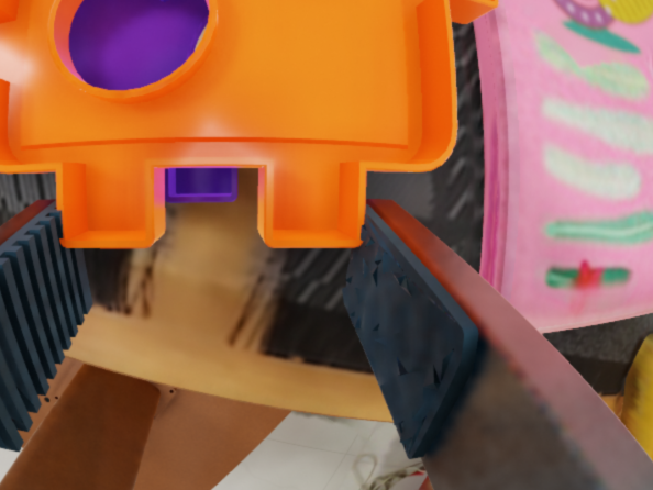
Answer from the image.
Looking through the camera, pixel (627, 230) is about 11.9 centimeters away.
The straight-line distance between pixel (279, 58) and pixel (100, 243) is 4.9 centimeters.
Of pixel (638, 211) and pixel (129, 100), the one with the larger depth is pixel (638, 211).
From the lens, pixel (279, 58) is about 7.1 centimeters away.
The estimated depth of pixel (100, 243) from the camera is 5.9 centimeters.
